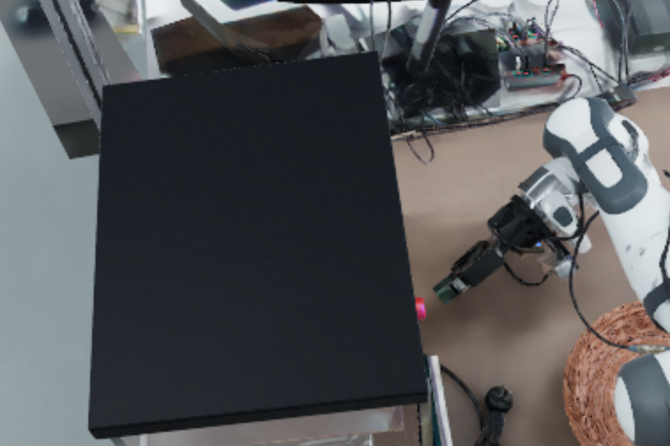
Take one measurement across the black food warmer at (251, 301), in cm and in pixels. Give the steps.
True size ≈ 35.4 cm
Endpoints: (91, 322), (411, 281)
Size in the image = √((411 − 91)² + (322 − 281)²) = 323 px
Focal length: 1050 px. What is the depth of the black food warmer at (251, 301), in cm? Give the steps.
Depth = focal length × true size / size in the image = 1050 × 35.4 / 323 = 115.1 cm
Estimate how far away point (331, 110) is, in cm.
128.4
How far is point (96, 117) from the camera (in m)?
1.69
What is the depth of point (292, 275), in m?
1.17
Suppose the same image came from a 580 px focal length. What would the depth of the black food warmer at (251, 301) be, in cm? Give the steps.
Depth = focal length × true size / size in the image = 580 × 35.4 / 323 = 63.6 cm
